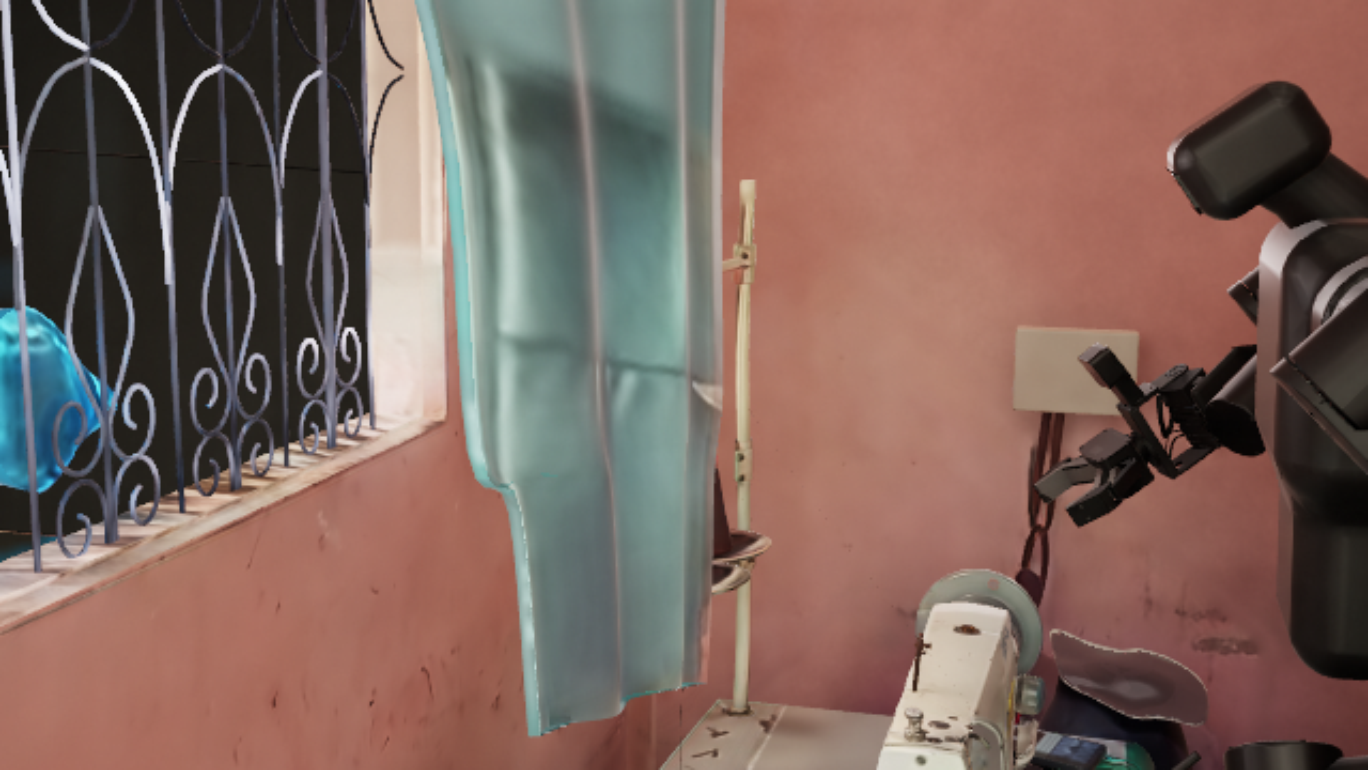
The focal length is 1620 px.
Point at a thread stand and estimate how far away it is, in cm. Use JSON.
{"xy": [723, 578], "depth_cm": 170.5}
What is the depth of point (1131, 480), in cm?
179.3
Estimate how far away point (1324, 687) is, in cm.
223.6
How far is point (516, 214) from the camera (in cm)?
69.7
